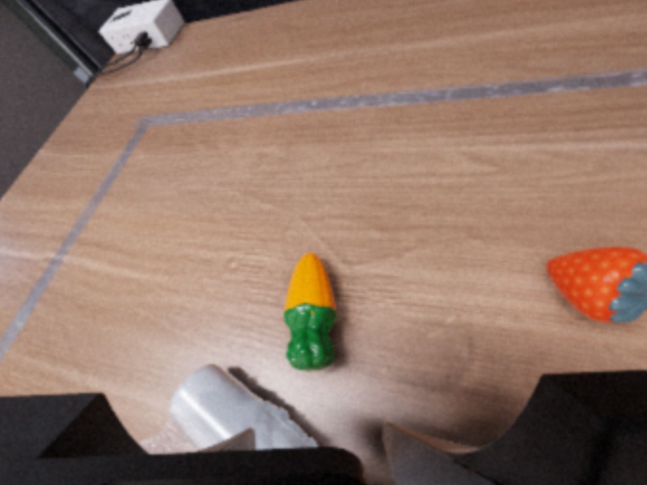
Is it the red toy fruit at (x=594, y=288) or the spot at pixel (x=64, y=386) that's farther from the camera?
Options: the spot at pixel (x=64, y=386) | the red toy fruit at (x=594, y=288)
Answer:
the spot at pixel (x=64, y=386)
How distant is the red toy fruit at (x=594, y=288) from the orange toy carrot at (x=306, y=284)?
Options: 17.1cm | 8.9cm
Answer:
17.1cm
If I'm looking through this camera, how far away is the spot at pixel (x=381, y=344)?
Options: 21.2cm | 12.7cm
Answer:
21.2cm
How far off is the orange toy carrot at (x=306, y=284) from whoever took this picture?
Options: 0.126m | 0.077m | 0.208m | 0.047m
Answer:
0.208m
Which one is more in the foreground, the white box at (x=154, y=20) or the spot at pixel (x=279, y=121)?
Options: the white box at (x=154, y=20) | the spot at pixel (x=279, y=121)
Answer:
the spot at pixel (x=279, y=121)
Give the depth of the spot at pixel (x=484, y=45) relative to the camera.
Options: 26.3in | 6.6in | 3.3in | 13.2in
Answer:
13.2in
